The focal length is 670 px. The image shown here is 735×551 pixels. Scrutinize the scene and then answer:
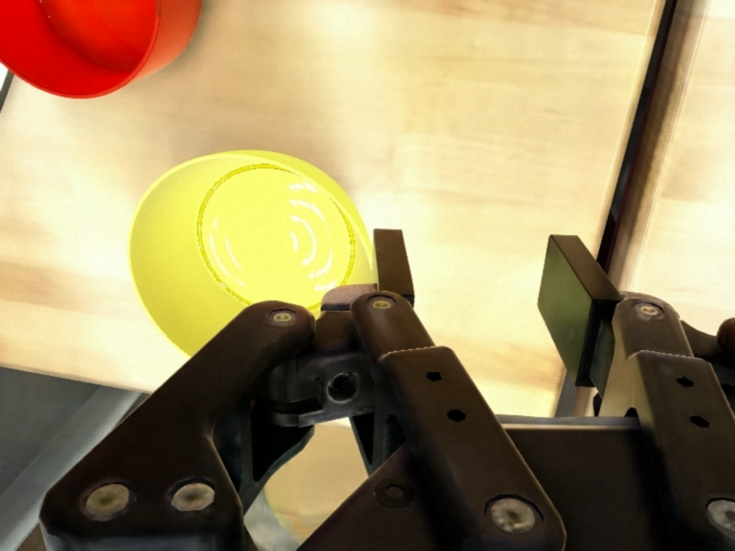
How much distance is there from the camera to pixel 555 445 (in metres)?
0.095

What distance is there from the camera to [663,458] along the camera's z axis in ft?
0.283

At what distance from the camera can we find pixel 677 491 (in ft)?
0.264

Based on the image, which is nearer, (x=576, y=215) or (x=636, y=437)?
(x=636, y=437)

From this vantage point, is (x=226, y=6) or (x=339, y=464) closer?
(x=226, y=6)

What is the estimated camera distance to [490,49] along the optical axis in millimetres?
290

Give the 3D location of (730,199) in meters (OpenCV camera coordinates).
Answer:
(0.164, -0.034, 0.302)

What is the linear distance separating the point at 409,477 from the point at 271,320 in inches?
1.66

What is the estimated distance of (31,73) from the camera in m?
0.286

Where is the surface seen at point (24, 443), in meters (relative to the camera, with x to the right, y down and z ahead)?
(-0.298, 0.146, 0.581)

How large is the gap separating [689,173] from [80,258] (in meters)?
0.319

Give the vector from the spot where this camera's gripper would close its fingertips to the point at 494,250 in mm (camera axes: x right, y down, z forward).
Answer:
(36, -11, 158)

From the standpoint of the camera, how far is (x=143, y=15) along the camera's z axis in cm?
30.7

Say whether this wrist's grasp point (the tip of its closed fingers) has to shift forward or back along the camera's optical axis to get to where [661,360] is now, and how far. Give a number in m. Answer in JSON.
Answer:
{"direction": "back", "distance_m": 0.070}

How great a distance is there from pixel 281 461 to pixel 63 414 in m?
0.570

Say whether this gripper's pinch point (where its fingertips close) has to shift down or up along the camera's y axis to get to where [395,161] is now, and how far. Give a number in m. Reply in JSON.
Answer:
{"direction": "up", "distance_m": 0.053}

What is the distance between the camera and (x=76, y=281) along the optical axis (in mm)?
387

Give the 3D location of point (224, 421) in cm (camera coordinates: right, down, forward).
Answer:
(-2.1, 2.2, 9.9)

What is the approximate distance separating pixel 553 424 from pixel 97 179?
1.029 feet

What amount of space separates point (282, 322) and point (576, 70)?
22.2cm

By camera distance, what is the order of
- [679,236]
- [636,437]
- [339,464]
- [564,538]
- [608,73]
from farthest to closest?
[339,464] → [679,236] → [608,73] → [636,437] → [564,538]

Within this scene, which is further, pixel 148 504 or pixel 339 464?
pixel 339 464

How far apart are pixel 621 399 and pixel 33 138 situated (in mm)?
335

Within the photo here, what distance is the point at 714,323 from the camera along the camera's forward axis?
33.0 cm

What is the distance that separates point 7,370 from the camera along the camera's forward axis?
2.205 ft

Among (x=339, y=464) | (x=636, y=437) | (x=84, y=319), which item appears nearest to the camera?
(x=636, y=437)

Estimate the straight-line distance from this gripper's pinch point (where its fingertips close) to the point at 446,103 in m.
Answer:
0.151
